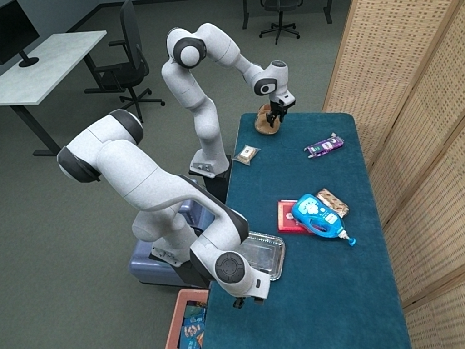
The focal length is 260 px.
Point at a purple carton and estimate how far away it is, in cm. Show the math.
Pixel: (336, 144)
Edges: (309, 155), (340, 137)
Apparent size = √((340 − 309)² + (155 − 137)²) = 36 px
True size ≈ 20.5 cm
Depth = focal length × true size ÷ apparent size = 260 × 20.5 ÷ 36 = 148.1 cm
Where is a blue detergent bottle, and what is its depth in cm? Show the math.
Pixel: (300, 210)
Edges: (296, 202), (339, 233)
Apparent size = √((339 − 296)² + (233 − 202)²) = 53 px
True size ≈ 21.8 cm
Depth = focal length × true size ÷ apparent size = 260 × 21.8 ÷ 53 = 106.9 cm
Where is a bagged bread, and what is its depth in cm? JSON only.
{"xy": [247, 149], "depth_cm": 147.4}
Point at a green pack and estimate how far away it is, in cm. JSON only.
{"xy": [194, 310], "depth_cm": 150.2}
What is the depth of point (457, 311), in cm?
106.1
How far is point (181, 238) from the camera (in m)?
1.00
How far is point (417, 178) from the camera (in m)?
1.37
